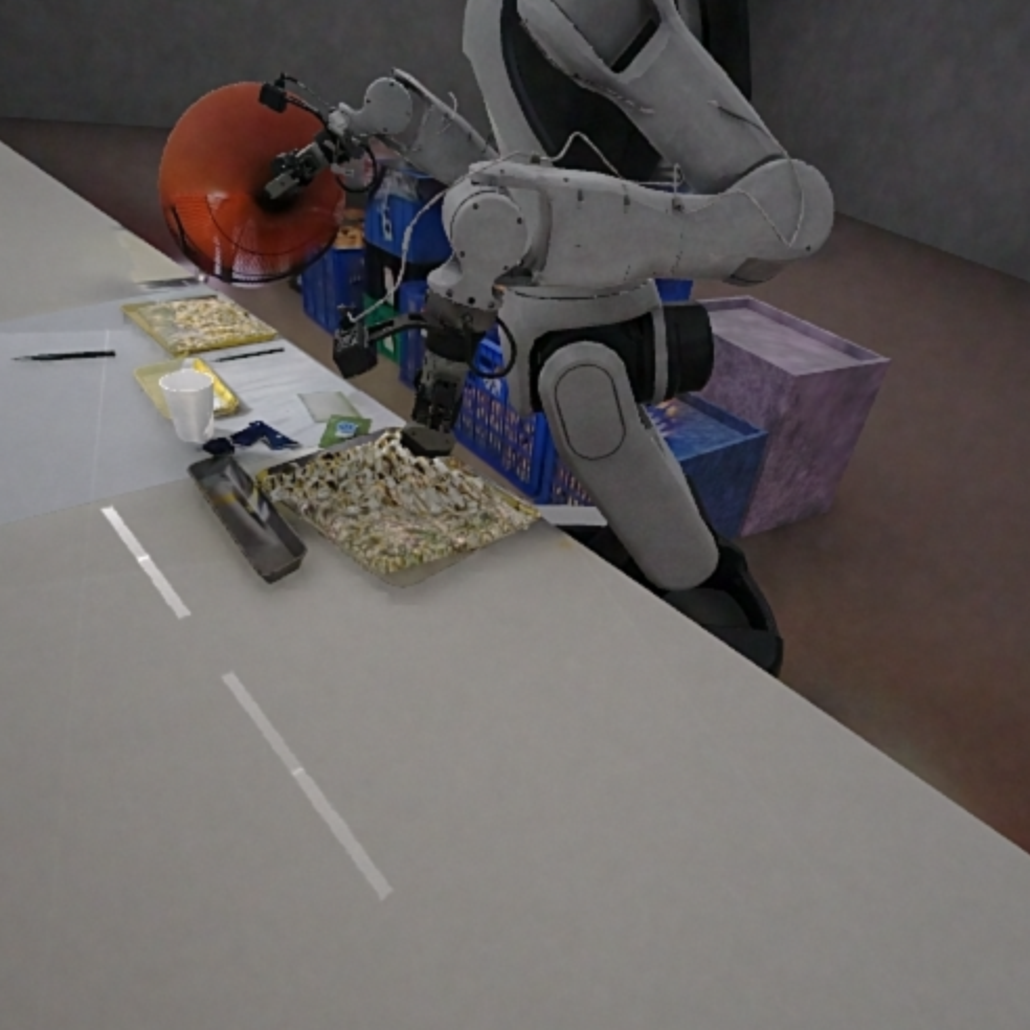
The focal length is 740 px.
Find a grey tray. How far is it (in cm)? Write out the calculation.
Location: (218, 476)
Opposite edges: (226, 529), (267, 499)
Span in the image = √((267 − 226)² + (529 − 499)²) = 51 px
True span ≈ 6.2 cm
Distance from the camera = focal length × true span ÷ span in the image = 740 × 6.2 ÷ 51 = 90.0 cm
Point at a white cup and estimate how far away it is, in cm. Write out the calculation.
Location: (191, 398)
Opposite edges: (186, 370), (186, 441)
Span in the image = 441 − 370 = 71 px
True span ≈ 9.9 cm
Distance from the camera = focal length × true span ÷ span in the image = 740 × 9.9 ÷ 71 = 103.2 cm
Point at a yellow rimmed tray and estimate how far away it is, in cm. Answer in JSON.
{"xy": [135, 317], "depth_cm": 137.0}
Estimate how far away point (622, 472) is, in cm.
120.7
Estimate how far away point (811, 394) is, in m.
2.13
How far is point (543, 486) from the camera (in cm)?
241.6
